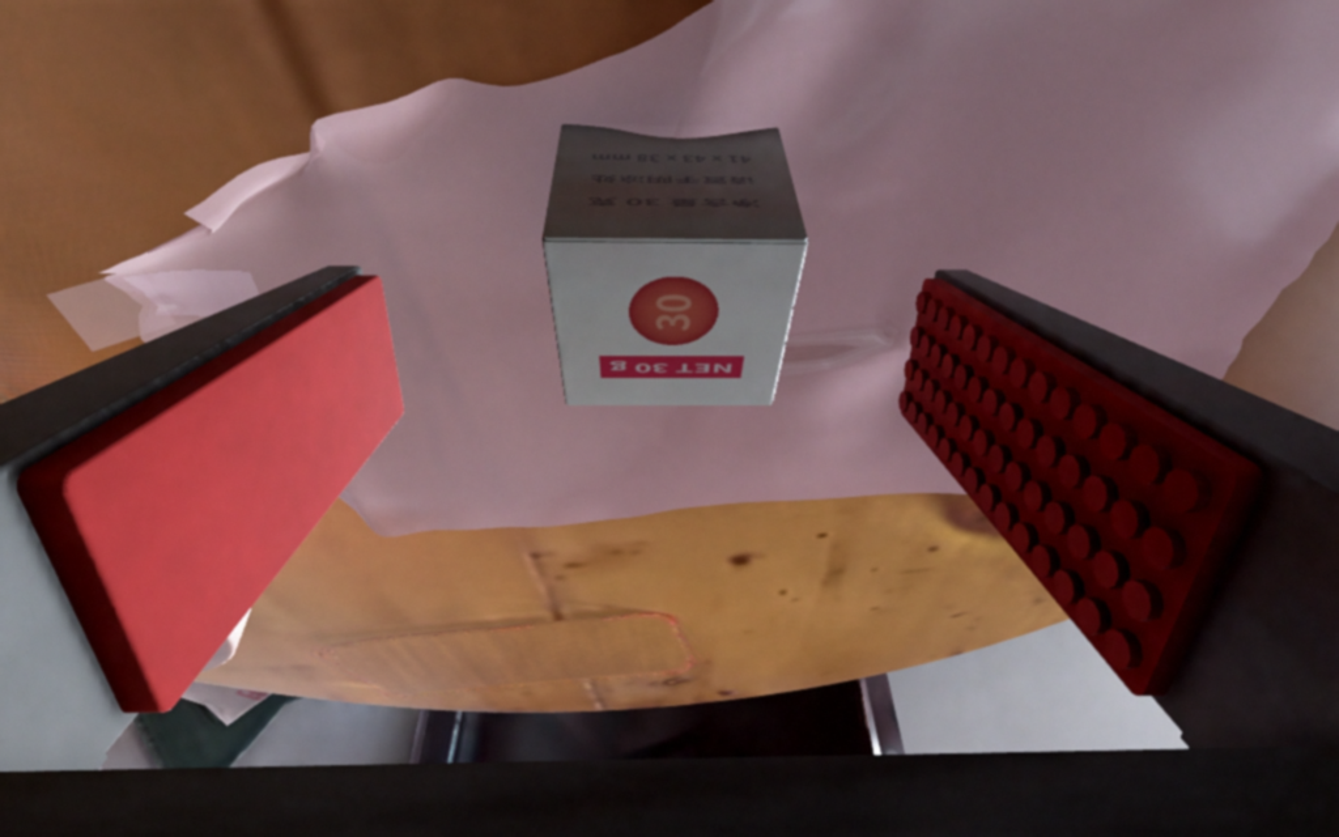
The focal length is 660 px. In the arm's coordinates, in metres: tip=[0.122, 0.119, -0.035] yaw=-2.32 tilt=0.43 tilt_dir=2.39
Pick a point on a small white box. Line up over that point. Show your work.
Small white box: at (715, 279)
Going straight down, the gripper lands at: (651, 287)
Gap right in the image ≈ 0.011 m
Gap up in the image ≈ 0.002 m
Image right, in the arm's axes = (cos(yaw), sin(yaw)) = (cos(-2.32), sin(-2.32)) = (-0.681, -0.732)
Image up, in the arm's axes = (-sin(yaw), cos(yaw)) = (0.732, -0.681)
Move = gap right × image right + gap up × image up = 0.011 × (-0.681, -0.732) + 0.002 × (0.732, -0.681) = (-0.006, -0.009) m
Target = tip + move = (0.122, 0.119) + (-0.006, -0.009) = (0.116, 0.110) m
Distance to move = √((-0.006)² + (-0.009)²) = 0.011 m
Lined up before moving (within 0.02 m)? 0.011 < 0.02, so yes
